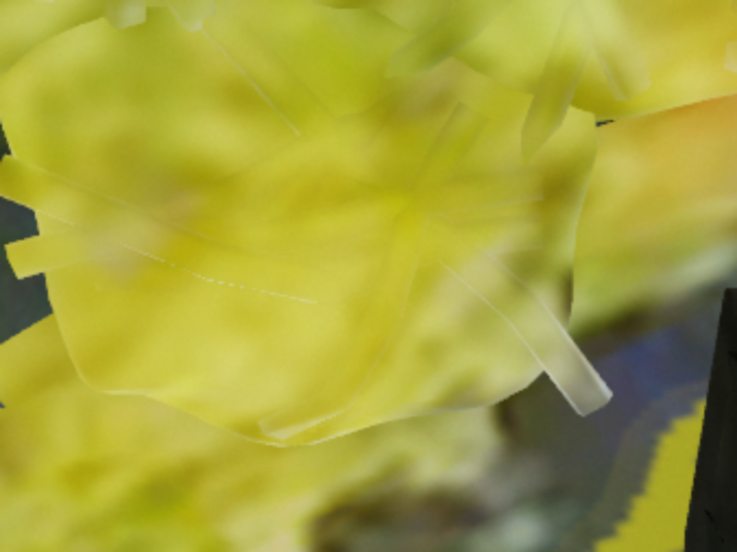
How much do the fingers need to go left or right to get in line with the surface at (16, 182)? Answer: left by 25 millimeters
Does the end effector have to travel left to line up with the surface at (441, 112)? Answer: no
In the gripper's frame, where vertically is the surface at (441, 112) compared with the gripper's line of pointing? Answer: up by 12 millimeters
